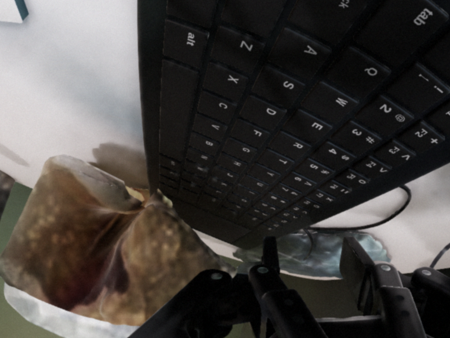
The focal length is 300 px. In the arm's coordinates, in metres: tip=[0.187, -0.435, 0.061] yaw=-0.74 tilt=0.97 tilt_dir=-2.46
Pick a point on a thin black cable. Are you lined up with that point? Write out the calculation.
Thin black cable: at (408, 202)
Spot straight below the gripper: (318, 199)
Error right in the picture ≈ 0.068 m
Error up in the picture ≈ -0.015 m
Picture right, in the arm's axes = (cos(yaw), sin(yaw)) = (cos(-0.74), sin(-0.74)) = (0.738, -0.674)
Picture up, in the arm's axes = (-sin(yaw), cos(yaw)) = (0.674, 0.738)
Move = error right · picture right + error up · picture up = 0.068 · (0.738, -0.674) + (-0.015) · (0.674, 0.738) = (0.040, -0.057) m
Goal = tip + move = (0.187, -0.435) + (0.040, -0.057) = (0.227, -0.492) m
Distance to move = √(0.040² + (-0.057)²) = 0.070 m
Lined up (within 0.02 m)? 0.070 ≥ 0.02, so no
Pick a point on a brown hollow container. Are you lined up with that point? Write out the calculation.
Brown hollow container: at (71, 219)
Spot straight below the gripper: (318, 199)
Error right in the picture ≈ -0.182 m
Error up in the picture ≈ -0.040 m
Picture right, in the arm's axes = (cos(yaw), sin(yaw)) = (cos(-0.74), sin(-0.74)) = (0.738, -0.674)
Picture up, in the arm's axes = (-sin(yaw), cos(yaw)) = (0.674, 0.738)
Move = error right · picture right + error up · picture up = -0.182 · (0.738, -0.674) + (-0.040) · (0.674, 0.738) = (-0.161, 0.093) m
Goal = tip + move = (0.187, -0.435) + (-0.161, 0.093) = (0.026, -0.342) m
Distance to move = √((-0.161)² + 0.093²) = 0.186 m
Lined up (within 0.02 m)? 0.186 ≥ 0.02, so no
